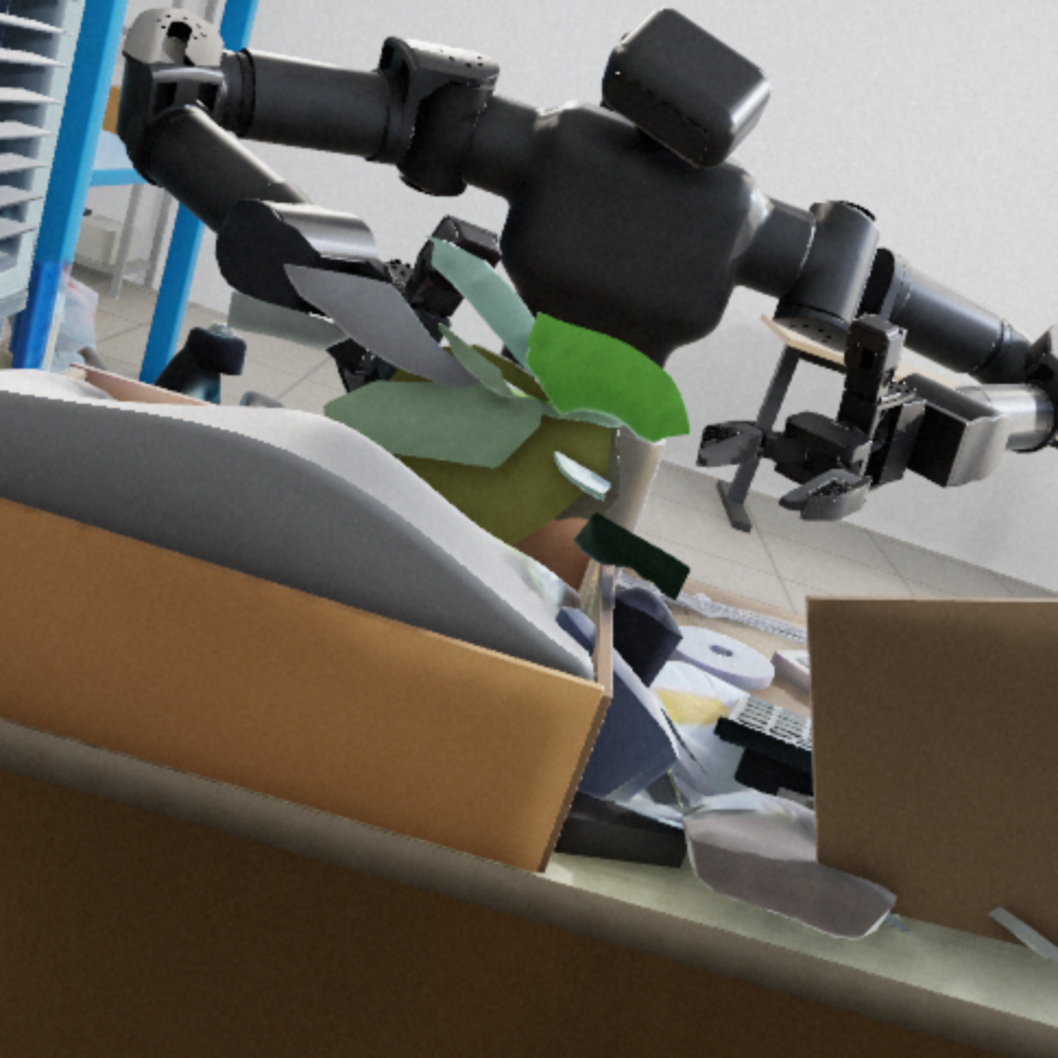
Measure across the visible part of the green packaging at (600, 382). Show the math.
True size ≈ 10.0 cm
Edges: (526, 358), (687, 411)
Apparent size = √((687 - 526)² + (411 - 358)²) = 169 px
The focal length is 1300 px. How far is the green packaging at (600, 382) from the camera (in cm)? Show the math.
Distance from the camera = focal length · true size / apparent size = 1300 · 10.0 / 169 = 76.9 cm
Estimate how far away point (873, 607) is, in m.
0.592
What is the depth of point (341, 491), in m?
0.589
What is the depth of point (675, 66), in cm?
125.1
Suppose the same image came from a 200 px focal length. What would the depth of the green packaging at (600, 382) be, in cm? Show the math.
Distance from the camera = focal length · true size / apparent size = 200 · 10.0 / 169 = 11.8 cm
